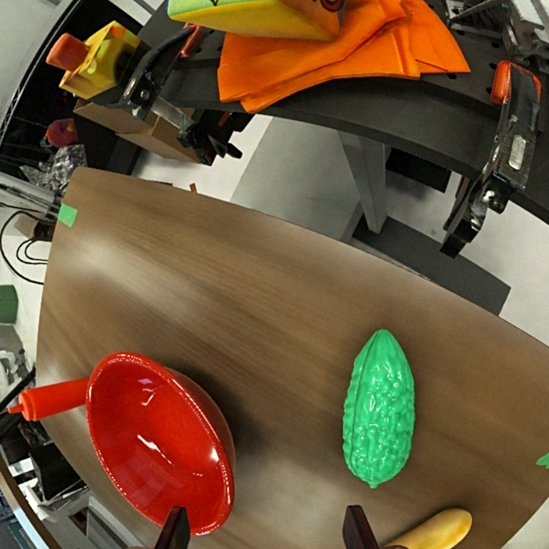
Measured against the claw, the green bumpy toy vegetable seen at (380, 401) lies right.
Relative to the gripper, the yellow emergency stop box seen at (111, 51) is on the left.
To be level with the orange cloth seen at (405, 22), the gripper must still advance 0.008 m.
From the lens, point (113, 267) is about 0.268 m away.
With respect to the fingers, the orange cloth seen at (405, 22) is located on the right.
